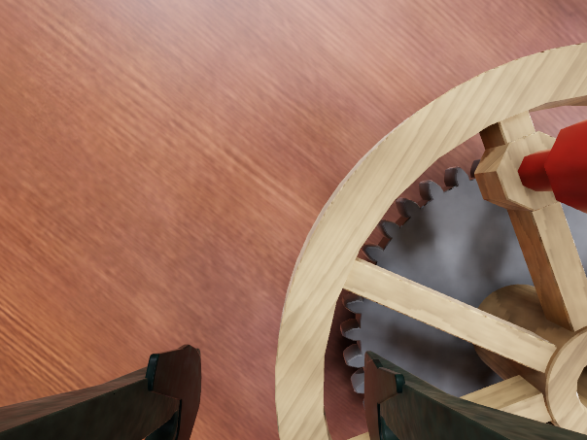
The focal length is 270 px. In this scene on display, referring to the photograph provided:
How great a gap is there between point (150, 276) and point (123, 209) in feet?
0.09

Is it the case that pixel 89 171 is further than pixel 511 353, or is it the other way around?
pixel 89 171

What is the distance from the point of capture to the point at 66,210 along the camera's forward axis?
0.343 ft

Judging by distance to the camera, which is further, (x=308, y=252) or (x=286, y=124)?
(x=286, y=124)

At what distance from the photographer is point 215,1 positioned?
3.81 inches

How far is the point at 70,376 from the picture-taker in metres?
0.11

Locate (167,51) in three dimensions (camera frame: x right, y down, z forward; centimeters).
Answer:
(-4.6, -6.2, 9.9)

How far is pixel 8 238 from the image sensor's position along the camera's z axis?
0.11 meters

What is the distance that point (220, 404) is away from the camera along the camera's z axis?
0.11 metres

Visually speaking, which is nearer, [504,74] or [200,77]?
[504,74]

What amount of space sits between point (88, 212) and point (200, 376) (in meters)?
0.08

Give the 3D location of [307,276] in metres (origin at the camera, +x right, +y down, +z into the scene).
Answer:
(0.003, 0.012, 0.060)

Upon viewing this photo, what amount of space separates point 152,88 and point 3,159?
63mm

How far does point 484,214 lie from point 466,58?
5.9 centimetres

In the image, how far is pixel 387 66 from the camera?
0.321 ft

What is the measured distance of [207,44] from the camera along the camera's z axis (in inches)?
3.86

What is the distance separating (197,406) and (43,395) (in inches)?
3.52

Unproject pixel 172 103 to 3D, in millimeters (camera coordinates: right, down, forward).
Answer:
(-45, -44, 100)

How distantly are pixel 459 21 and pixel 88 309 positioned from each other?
0.18 m

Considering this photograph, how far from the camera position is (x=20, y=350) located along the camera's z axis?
0.11 meters

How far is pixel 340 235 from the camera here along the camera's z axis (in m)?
0.06
